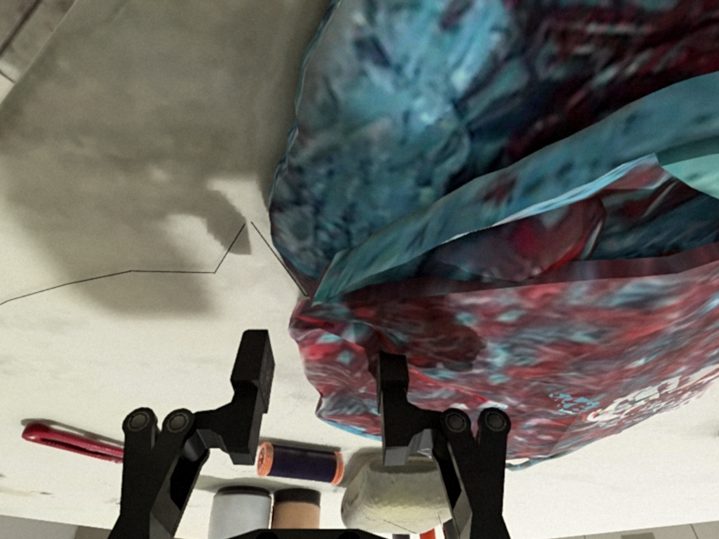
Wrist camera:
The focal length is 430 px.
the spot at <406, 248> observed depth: 3.5 in
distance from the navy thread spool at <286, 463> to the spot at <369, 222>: 9.4 in
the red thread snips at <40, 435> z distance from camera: 9.9 in
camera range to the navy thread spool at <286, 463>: 11.2 in
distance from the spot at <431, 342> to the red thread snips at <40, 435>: 10.3 in
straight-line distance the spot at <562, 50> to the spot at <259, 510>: 15.9 in
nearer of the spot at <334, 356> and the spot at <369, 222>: the spot at <369, 222>
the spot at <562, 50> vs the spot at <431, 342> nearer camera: the spot at <562, 50>
